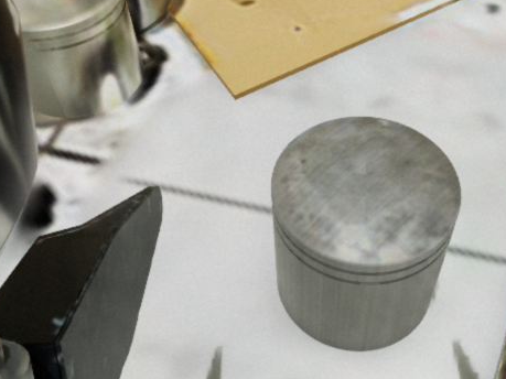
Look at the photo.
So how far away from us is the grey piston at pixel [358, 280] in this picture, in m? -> ~0.169 m
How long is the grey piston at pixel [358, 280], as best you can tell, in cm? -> ~7.4 cm
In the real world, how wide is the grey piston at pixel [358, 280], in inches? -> ~2.0 in
